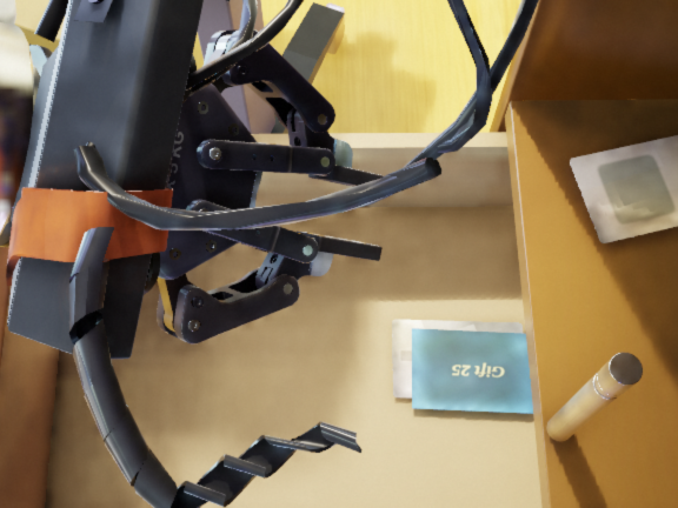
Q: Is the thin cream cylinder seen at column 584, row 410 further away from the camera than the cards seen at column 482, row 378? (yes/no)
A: no
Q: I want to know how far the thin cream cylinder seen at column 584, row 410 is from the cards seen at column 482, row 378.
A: 19.2 cm
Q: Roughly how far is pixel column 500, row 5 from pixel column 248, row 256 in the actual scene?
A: 141.3 cm
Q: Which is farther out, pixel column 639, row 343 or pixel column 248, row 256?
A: pixel column 248, row 256
